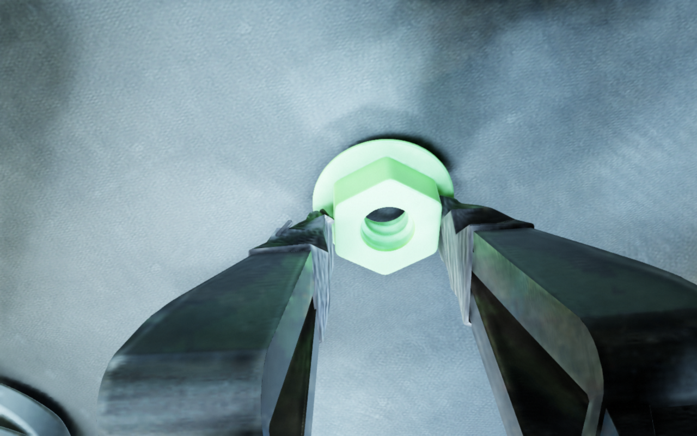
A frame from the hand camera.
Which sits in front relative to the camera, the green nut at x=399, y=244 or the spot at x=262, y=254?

the spot at x=262, y=254

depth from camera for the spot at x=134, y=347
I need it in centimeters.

7.8 centimeters

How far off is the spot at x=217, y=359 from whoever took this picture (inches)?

3.0 inches

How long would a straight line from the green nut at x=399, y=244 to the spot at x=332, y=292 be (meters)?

0.042 meters

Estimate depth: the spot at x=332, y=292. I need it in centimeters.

18.3 centimeters

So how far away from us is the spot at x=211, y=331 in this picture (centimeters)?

8.3 centimeters

